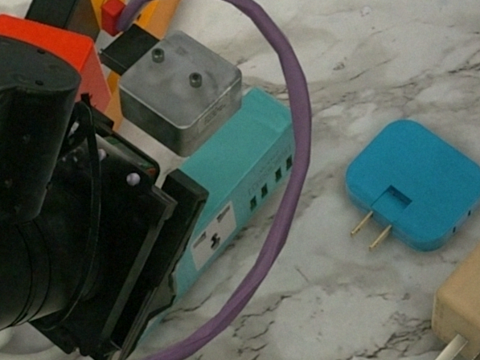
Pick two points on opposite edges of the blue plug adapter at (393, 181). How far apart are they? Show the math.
True size ≈ 6.7 cm
Edge pixels: (361, 152), (453, 236)
Size in pixels = √((453 − 361)² + (236 − 152)²) = 125 px
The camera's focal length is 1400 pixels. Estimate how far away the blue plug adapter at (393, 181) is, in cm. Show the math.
Distance from the camera = focal length × true size ÷ size in pixels = 1400 × 6.7 ÷ 125 = 75.0 cm
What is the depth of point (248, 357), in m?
0.739
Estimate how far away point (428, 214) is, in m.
0.741
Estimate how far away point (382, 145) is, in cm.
76.4
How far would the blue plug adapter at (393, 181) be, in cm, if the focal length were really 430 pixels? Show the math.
Distance from the camera = focal length × true size ÷ size in pixels = 430 × 6.7 ÷ 125 = 23.0 cm
